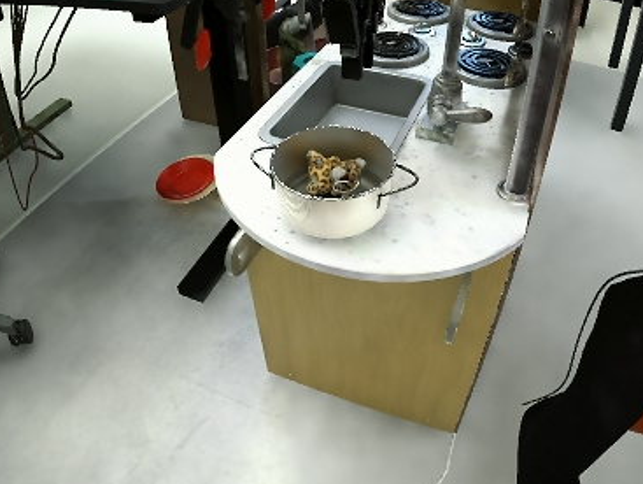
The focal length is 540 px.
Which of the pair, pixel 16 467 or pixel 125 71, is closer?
pixel 16 467

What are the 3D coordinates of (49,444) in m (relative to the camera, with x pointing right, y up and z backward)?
(-0.547, -0.423, -0.955)

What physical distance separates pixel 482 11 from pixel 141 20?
0.683 metres

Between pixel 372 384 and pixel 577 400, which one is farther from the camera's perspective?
pixel 372 384

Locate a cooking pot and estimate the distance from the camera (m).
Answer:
[340, 139], 0.599 m

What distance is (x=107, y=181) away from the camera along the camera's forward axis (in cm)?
155.9

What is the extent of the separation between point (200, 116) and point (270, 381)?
1025 millimetres

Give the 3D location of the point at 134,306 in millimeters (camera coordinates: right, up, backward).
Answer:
(-440, -157, -1218)

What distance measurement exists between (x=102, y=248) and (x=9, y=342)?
360 mm

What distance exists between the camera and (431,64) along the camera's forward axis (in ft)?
2.738

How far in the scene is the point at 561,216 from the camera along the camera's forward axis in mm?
1388

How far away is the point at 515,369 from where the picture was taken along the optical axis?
1.064m

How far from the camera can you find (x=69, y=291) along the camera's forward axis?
1246mm

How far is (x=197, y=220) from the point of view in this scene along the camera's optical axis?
1427 millimetres

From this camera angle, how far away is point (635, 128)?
5.560 feet

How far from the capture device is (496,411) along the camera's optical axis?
0.998m

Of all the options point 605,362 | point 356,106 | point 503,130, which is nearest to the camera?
point 605,362

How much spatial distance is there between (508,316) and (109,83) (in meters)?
1.756
